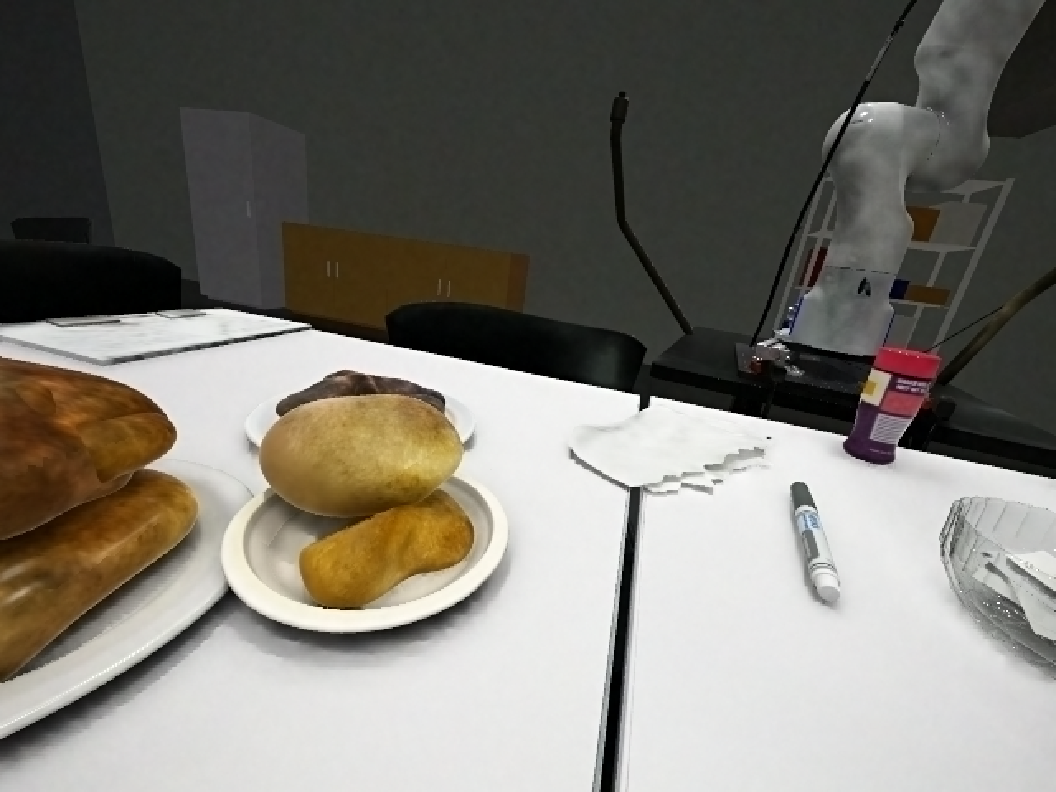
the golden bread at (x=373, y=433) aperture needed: 6.4 cm
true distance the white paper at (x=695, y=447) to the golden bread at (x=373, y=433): 31.3 cm
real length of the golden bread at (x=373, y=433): 10.5 cm
